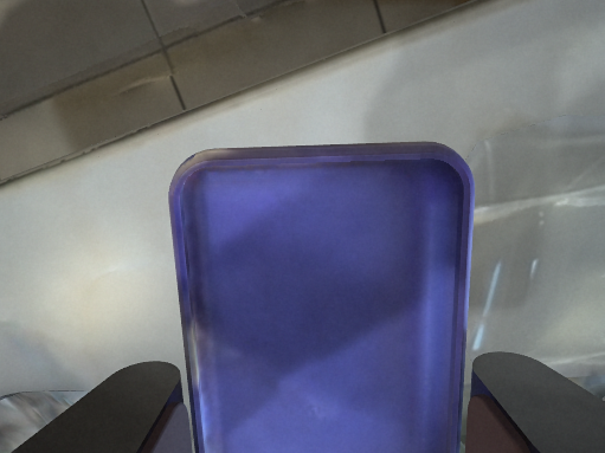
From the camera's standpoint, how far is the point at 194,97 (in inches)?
39.59

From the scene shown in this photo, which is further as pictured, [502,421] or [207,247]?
[207,247]

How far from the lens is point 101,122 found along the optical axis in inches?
40.09

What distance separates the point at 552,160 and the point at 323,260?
7.70 inches

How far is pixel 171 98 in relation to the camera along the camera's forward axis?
1006 millimetres

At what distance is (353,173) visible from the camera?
122 mm

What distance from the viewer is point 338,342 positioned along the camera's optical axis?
134mm

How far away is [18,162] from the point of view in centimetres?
103.9

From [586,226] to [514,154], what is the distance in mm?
62

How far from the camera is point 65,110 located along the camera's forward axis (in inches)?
39.85

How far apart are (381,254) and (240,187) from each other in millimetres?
43

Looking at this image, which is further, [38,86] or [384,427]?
[38,86]

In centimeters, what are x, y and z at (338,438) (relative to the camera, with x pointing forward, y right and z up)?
(14.2, 1.1, -6.6)

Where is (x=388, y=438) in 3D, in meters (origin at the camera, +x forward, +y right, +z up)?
(0.142, 0.027, -0.066)

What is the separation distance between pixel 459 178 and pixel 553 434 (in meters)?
0.062

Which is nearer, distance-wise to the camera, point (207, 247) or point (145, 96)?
point (207, 247)

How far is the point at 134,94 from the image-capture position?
100.4 centimetres
